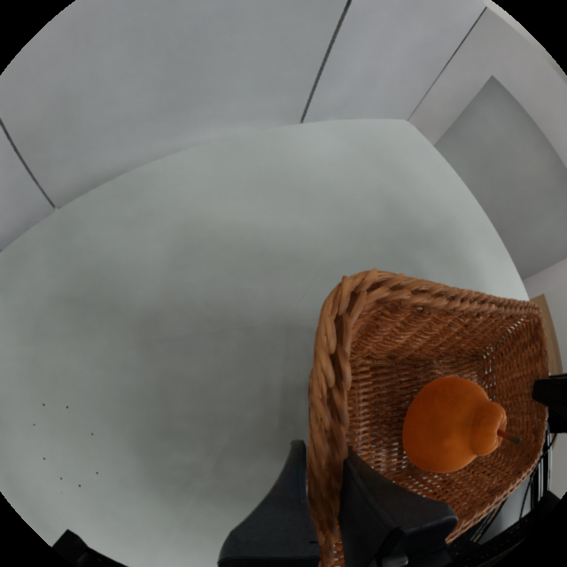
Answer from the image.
Operator: Is the orange produce near (x=466, y=423) within a radius of 5cm around the gripper fingertips?
Robot: no
